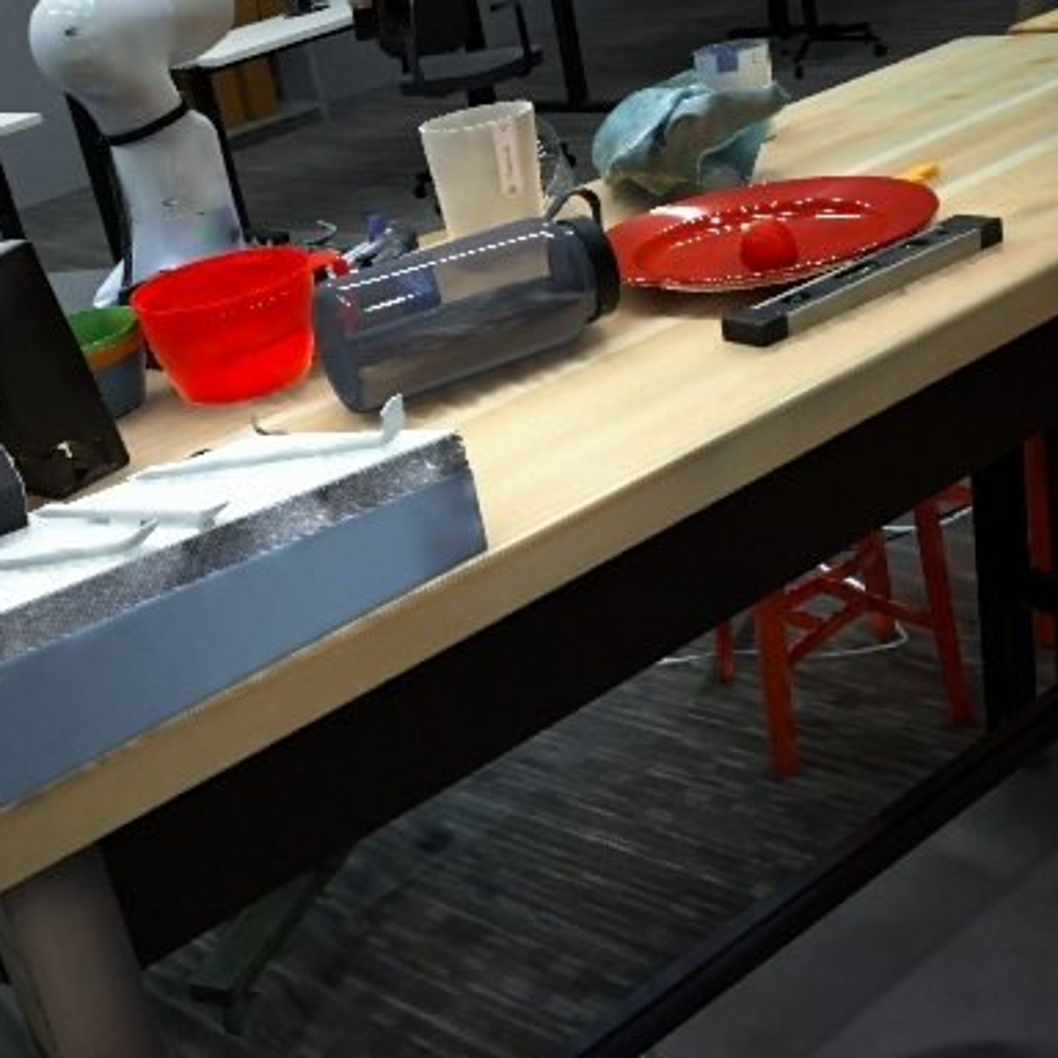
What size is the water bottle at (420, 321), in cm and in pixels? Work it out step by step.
True size ≈ 19.4 cm
Edge pixels: (320, 355), (593, 264)
Size in pixels = sqrt((593 - 320)^2 + (355 - 264)^2) = 288 px
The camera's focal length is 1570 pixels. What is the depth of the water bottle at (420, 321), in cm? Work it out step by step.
Depth = focal length * true size / size in pixels = 1570 * 19.4 / 288 = 105.8 cm
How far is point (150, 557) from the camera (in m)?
0.700
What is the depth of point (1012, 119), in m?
1.408
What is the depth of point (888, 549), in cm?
276.7
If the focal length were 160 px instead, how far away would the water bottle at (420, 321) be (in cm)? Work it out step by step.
Depth = focal length * true size / size in pixels = 160 * 19.4 / 288 = 10.8 cm
